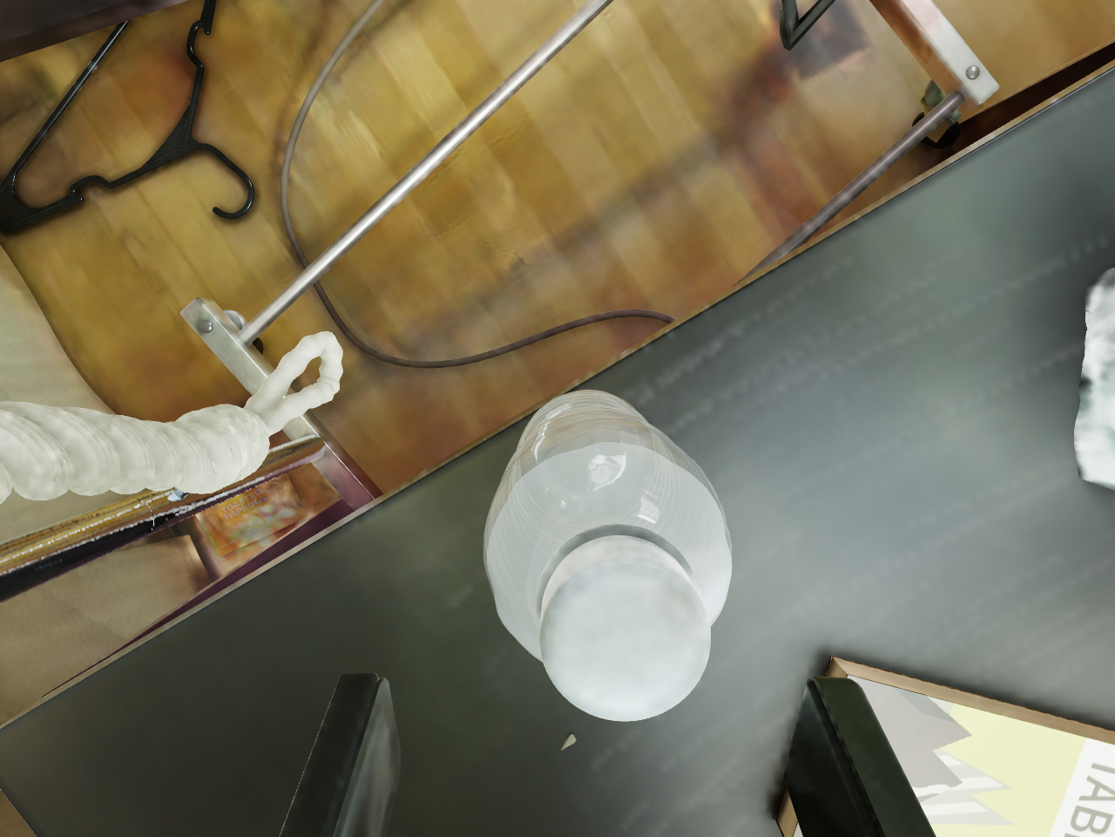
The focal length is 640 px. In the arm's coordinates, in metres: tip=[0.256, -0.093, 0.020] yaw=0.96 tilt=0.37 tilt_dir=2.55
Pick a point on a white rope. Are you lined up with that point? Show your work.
White rope: at (192, 463)
Spot straight below the gripper: (589, 658)
Offset right in the image: about -0.073 m
Offset up in the image: about 0.031 m
Image right, in the arm's axes = (cos(yaw), sin(yaw)) = (cos(0.96), sin(0.96)) = (0.574, 0.819)
Image up, in the arm's axes = (-sin(yaw), cos(yaw)) = (-0.819, 0.574)
Move = offset right * image right + offset up * image up = -0.073 * (0.574, 0.819) + 0.031 * (-0.819, 0.574) = (-0.067, -0.042) m
New position = tip + move = (0.256, -0.093) + (-0.067, -0.042) = (0.189, -0.135) m
Distance to move = sqrt((-0.067)^2 + (-0.042)^2) = 0.079 m
Lined up (within 0.02 m)? 0.079 >= 0.02, so no
